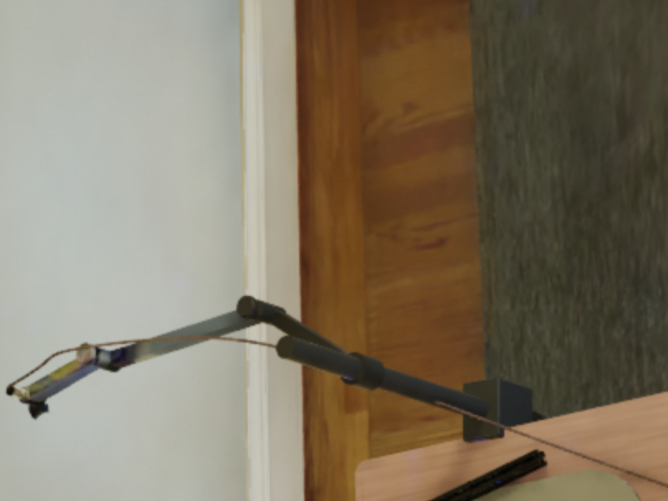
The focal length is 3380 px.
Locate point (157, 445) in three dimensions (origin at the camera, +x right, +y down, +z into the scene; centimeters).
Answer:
(-28.2, 31.2, 540.8)

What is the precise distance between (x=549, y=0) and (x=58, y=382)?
1.414 metres

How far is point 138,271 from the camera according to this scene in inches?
214.93

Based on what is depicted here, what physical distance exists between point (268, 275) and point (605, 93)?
26.54 inches

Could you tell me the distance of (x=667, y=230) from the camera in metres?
5.328

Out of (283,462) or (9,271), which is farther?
(283,462)

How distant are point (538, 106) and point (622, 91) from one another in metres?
0.165

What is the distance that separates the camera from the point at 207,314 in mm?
5581

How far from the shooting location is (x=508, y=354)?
5466mm

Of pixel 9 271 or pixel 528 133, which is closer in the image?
pixel 9 271

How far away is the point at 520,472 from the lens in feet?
14.412

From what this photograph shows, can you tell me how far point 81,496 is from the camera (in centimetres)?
523.5

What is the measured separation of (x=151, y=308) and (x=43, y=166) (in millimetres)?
312

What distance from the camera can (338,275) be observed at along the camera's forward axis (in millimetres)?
5734

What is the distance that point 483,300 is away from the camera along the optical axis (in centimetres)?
552.2

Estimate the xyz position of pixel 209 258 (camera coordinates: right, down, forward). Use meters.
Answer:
(-0.208, 0.014, 5.615)

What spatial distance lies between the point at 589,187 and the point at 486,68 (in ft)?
1.039

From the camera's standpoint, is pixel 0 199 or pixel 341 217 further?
pixel 341 217

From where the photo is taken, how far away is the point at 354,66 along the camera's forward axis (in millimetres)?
5817

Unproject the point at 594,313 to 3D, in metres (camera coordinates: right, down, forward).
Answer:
(0.415, 0.100, 5.379)

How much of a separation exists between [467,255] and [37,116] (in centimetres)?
76.0
